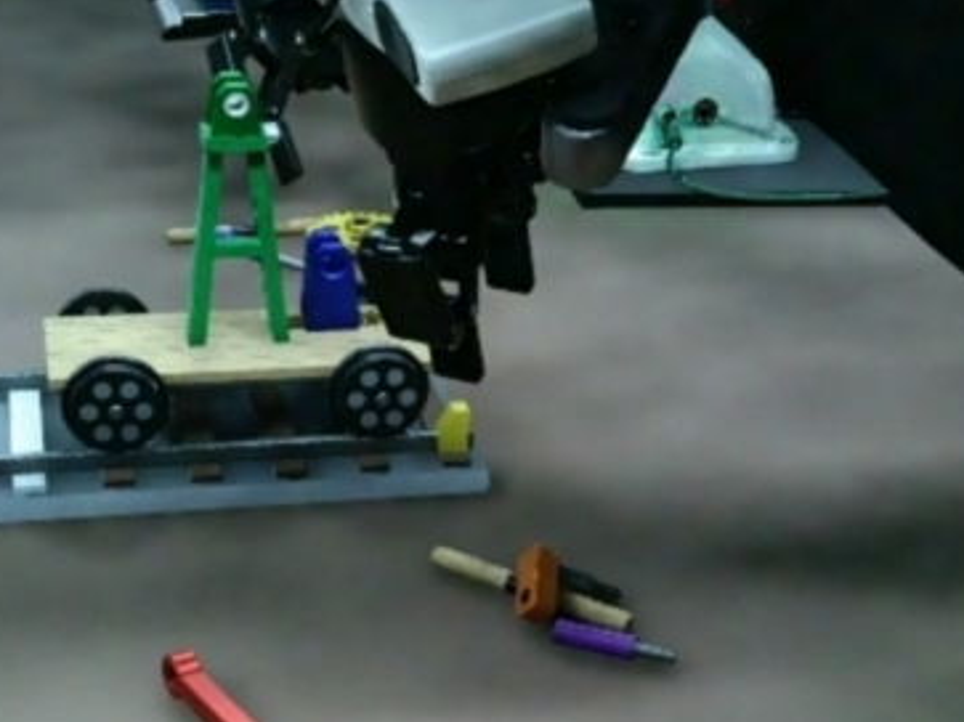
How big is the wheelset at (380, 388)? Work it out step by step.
True size ≈ 5.3 cm
Edges: (342, 426), (413, 356)
Apparent size = √((413 − 342)² + (426 − 356)²) = 100 px
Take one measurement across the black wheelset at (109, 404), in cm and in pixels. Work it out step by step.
True size ≈ 5.4 cm
Edges: (61, 404), (169, 404)
Apparent size = 169 − 61 = 108 px
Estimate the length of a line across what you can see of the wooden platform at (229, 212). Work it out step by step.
True size ≈ 15.7 cm
Edges: (221, 72), (240, 384)
Apparent size = √((240 − 221)² + (384 − 72)²) = 313 px
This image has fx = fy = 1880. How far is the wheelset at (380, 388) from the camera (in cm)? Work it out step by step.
Depth = focal length × true size ÷ apparent size = 1880 × 5.3 ÷ 100 = 99.6 cm
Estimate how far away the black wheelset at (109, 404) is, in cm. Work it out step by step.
Depth = focal length × true size ÷ apparent size = 1880 × 5.4 ÷ 108 = 94.0 cm
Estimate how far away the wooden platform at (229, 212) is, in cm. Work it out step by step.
Depth = focal length × true size ÷ apparent size = 1880 × 15.7 ÷ 313 = 94.3 cm
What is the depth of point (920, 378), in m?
1.17
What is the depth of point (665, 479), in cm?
102.6
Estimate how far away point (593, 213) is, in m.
1.42
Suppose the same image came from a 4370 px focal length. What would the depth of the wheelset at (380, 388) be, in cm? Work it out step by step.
Depth = focal length × true size ÷ apparent size = 4370 × 5.3 ÷ 100 = 231.6 cm
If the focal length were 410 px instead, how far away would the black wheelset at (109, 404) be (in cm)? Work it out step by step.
Depth = focal length × true size ÷ apparent size = 410 × 5.4 ÷ 108 = 20.5 cm
